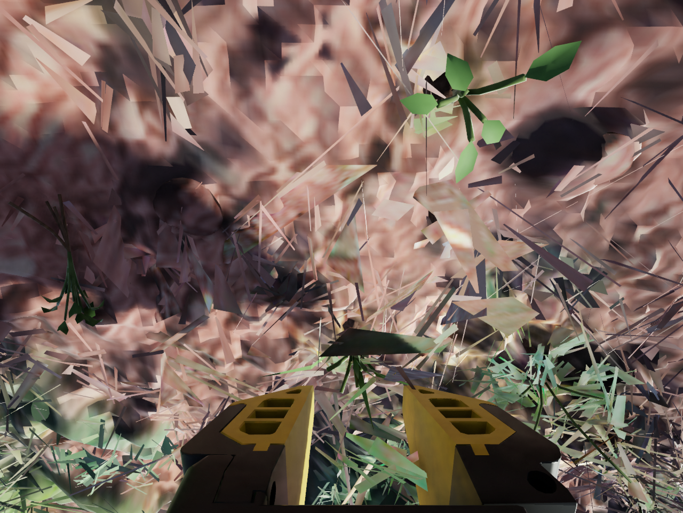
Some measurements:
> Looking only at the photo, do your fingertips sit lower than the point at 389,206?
Yes
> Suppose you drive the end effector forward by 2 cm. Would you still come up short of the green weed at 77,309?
No
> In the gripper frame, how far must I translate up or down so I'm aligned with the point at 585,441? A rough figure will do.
Down 0.06 m
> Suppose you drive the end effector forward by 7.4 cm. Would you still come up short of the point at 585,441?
No
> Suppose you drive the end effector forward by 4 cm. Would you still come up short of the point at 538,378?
No
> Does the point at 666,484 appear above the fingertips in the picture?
No
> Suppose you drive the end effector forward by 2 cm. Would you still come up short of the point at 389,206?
No
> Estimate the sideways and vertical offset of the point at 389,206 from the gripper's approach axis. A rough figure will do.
Right 0.01 m / up 0.08 m
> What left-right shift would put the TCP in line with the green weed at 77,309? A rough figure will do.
Left 0.12 m
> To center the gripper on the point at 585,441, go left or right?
Right
